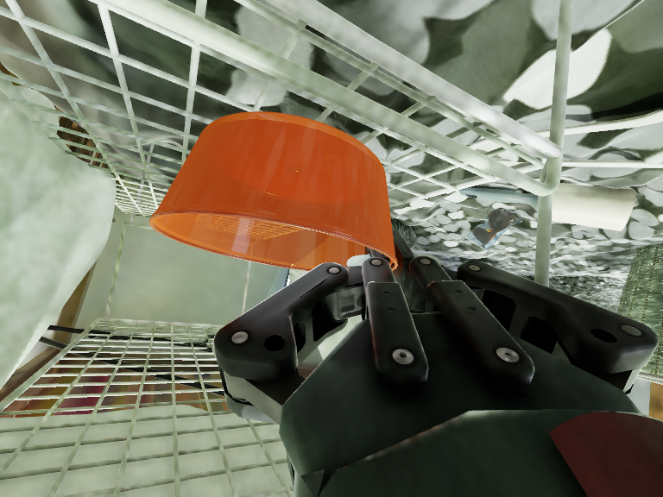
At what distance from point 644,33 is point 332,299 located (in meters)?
0.31

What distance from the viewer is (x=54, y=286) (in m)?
0.23

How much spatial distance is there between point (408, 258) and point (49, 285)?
0.27 m

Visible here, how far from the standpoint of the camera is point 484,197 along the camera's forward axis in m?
0.53

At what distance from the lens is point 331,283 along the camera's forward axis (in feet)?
0.37

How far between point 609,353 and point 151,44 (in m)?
0.43

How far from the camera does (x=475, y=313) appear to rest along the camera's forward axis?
3.41 inches

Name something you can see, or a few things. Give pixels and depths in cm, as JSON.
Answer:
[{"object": "white clothes hanger", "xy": [609, 126], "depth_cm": 29.0}, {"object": "white wire rack", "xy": [256, 54], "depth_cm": 7.7}]

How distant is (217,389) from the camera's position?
0.980 ft

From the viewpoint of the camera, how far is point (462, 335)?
8.2 centimetres

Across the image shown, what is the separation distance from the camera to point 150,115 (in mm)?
420

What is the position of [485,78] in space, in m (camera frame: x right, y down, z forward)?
(0.141, -0.155, 0.275)

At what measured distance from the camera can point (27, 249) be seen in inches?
7.84

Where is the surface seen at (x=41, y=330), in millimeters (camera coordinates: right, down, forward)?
(-226, 64, 234)

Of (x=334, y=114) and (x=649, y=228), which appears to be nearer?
(x=334, y=114)

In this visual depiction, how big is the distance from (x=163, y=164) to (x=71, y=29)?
0.31 metres

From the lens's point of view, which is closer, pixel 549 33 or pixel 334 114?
pixel 549 33

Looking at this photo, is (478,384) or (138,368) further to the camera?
(138,368)
